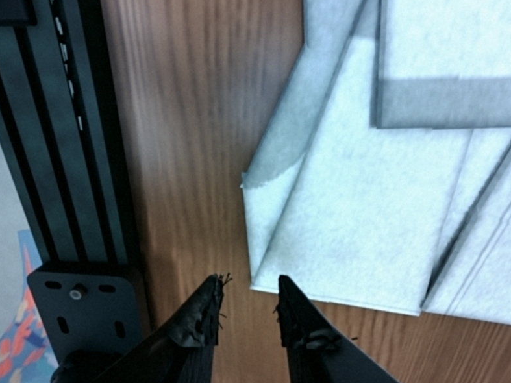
Input: Measure how far the spot at column 493, row 325 sits above or below the gripper's centerline in the wrist view. (in cm)
Output: 8.0 cm down
Input: What distance along the pointing axis separates the jaws from the spot at column 493, row 325? (in cm)
Output: approximately 5.5 cm
Input: The spot at column 493, row 325 left of the gripper?
Output: no
